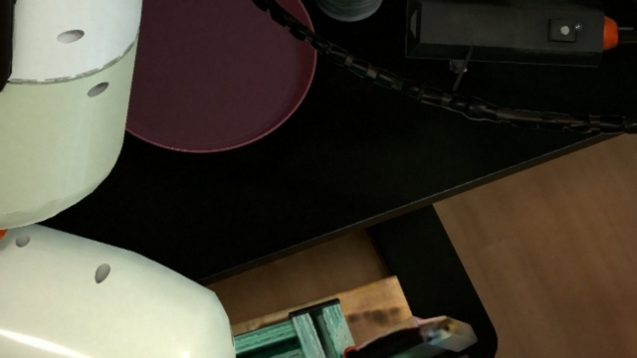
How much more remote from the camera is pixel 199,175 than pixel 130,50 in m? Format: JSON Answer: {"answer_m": 0.65}
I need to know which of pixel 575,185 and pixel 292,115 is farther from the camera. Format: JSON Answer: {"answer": "pixel 575,185"}
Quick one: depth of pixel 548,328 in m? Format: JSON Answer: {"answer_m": 2.26}
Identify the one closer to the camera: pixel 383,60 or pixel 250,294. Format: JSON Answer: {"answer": "pixel 383,60"}
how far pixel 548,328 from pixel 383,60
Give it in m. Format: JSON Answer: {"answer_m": 0.78}
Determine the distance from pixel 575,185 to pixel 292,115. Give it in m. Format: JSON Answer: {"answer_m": 0.88}
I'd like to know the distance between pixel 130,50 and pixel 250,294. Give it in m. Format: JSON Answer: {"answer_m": 1.41}
